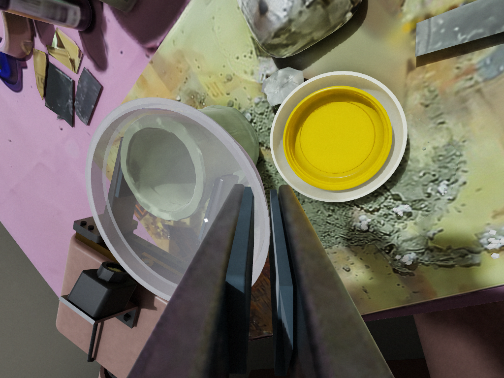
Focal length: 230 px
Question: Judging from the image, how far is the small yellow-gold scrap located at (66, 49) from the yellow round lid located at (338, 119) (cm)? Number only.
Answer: 28.6

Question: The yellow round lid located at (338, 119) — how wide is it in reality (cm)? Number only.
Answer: 6.6

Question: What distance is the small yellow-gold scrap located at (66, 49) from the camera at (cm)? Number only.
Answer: 24.3

